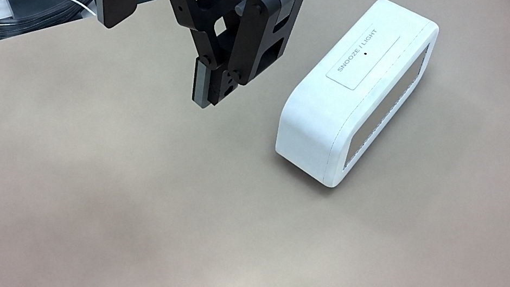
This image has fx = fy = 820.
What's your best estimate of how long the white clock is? 137 millimetres
